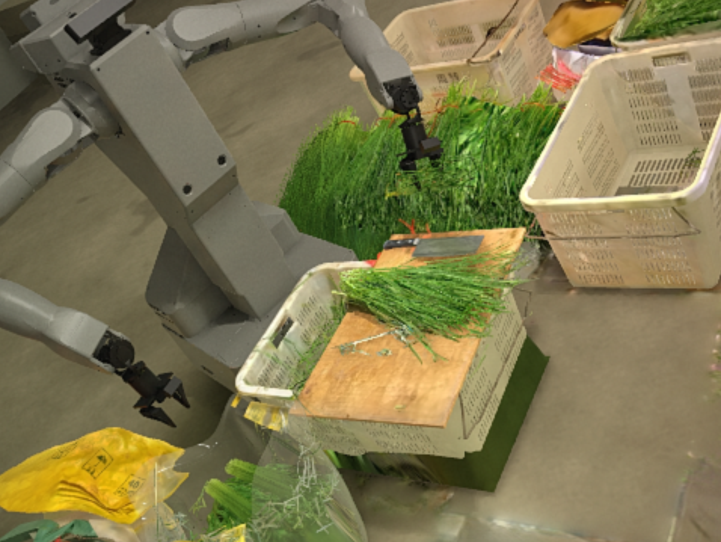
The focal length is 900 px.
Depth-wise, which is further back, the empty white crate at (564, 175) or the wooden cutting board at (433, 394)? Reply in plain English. Of the empty white crate at (564, 175) and the wooden cutting board at (433, 394), the one sitting further away is the empty white crate.
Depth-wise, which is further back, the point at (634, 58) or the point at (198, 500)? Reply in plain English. Of the point at (634, 58) and the point at (198, 500), the one sitting further away is the point at (634, 58).
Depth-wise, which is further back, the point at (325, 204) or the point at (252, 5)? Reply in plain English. Of the point at (325, 204) and the point at (252, 5), the one sitting further away is the point at (325, 204).
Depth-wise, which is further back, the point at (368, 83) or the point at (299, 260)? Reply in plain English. Of the point at (368, 83) and the point at (299, 260), the one sitting further away is the point at (299, 260).
